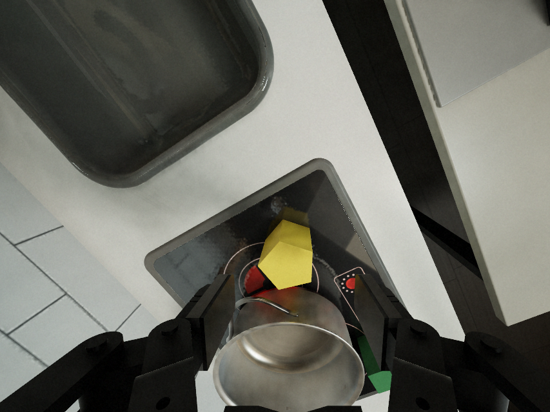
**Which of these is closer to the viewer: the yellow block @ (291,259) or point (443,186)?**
The yellow block @ (291,259)

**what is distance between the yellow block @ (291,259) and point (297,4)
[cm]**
16.9 cm

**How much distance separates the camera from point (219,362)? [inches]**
6.9 in

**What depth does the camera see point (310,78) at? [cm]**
15.3 cm

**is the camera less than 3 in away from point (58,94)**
No

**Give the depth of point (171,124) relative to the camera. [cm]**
23.3 cm

